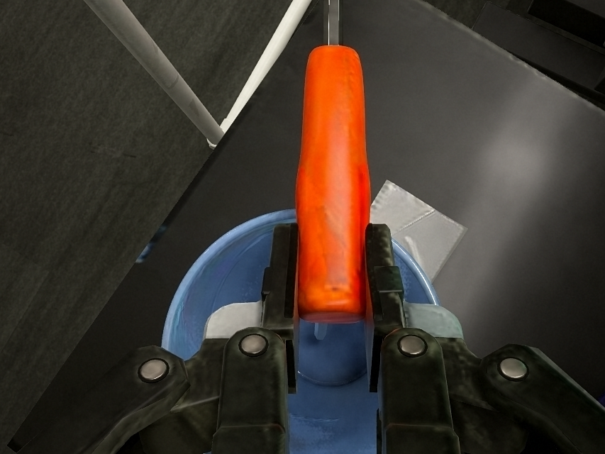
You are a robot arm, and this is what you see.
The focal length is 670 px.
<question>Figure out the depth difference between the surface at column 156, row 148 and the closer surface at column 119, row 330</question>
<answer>102.7 cm.</answer>
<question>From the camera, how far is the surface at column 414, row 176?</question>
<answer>34.7 cm.</answer>
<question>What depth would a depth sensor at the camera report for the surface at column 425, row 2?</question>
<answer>35.7 cm.</answer>
